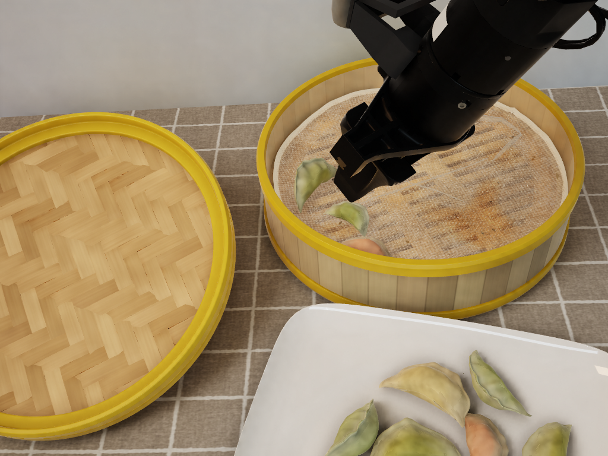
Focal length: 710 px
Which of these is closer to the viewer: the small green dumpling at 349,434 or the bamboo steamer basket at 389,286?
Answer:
the small green dumpling
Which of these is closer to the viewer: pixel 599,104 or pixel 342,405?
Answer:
pixel 342,405
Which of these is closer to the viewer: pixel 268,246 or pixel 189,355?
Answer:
pixel 189,355
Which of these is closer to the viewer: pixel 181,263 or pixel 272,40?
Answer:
pixel 181,263
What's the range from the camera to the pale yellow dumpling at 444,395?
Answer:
approximately 47.2 cm
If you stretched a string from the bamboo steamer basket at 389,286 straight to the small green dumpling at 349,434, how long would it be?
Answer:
approximately 12.0 cm
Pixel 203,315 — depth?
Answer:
approximately 50.8 cm
